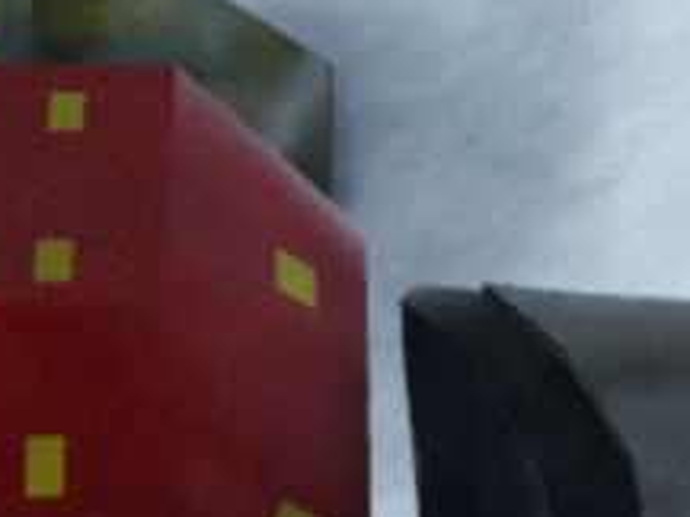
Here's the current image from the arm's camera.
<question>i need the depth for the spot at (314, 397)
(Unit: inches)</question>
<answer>That's 4.3 inches.</answer>
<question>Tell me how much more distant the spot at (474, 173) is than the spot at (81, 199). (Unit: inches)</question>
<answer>I'd say 0.9 inches.</answer>
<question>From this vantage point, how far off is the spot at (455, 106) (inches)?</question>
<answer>Roughly 5.0 inches from the viewpoint.</answer>
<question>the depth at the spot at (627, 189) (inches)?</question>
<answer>The depth is 5.2 inches.</answer>
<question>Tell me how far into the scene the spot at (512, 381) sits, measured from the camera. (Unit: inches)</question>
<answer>Its depth is about 3.3 inches.</answer>
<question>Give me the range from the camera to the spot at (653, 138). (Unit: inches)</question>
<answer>It's 5.1 inches away.</answer>
